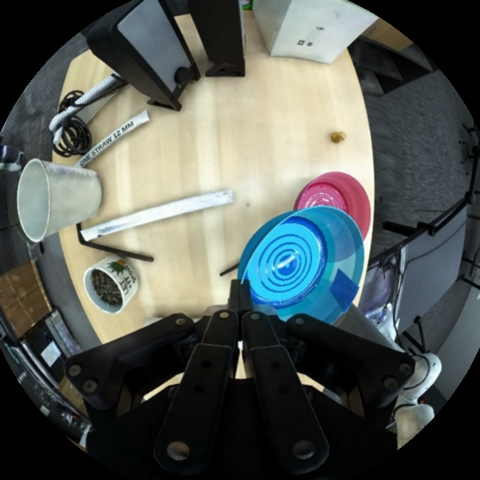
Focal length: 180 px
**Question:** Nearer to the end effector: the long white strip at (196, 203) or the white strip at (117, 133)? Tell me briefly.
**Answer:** The long white strip is the closer one.

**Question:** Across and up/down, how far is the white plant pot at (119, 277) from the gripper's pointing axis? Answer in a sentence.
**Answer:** The gripper should go 0.168 m to the left and 0.037 m down.

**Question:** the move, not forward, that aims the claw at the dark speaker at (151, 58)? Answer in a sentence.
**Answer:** The move is 0.083 m to the left and 0.206 m up.

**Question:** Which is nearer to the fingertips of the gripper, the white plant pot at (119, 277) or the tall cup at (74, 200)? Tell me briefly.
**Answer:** closer: the white plant pot

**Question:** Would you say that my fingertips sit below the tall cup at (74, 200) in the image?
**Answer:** Yes.

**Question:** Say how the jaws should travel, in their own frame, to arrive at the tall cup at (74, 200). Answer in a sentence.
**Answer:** Shift 0.203 m to the left, 0.074 m up and 0.052 m forward.

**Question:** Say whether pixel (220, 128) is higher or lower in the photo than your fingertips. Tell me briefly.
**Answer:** In the photo, pixel (220, 128) appears higher than the fingertips.

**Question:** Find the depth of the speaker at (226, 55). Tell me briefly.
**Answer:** About 0.139 m.

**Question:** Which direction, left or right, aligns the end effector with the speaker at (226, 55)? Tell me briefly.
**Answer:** Left.

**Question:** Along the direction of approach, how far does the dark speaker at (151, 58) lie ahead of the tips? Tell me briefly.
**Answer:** 0.022 m along the approach axis.

